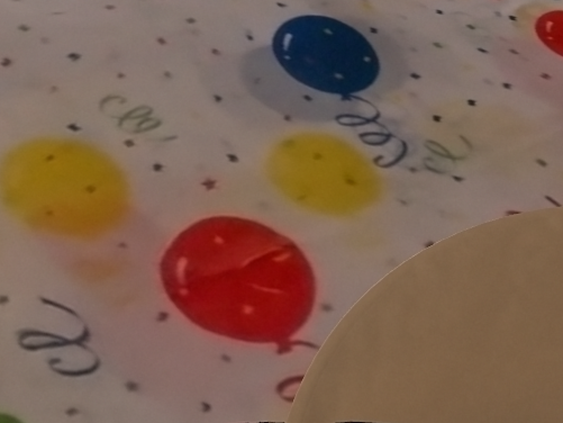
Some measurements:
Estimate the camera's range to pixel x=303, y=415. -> 14.2 cm
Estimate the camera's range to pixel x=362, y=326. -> 15.5 cm
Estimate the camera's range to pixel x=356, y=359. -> 15.9 cm
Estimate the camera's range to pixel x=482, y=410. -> 19.7 cm
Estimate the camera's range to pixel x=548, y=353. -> 19.3 cm
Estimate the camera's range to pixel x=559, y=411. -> 19.9 cm
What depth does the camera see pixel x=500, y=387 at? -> 19.6 cm
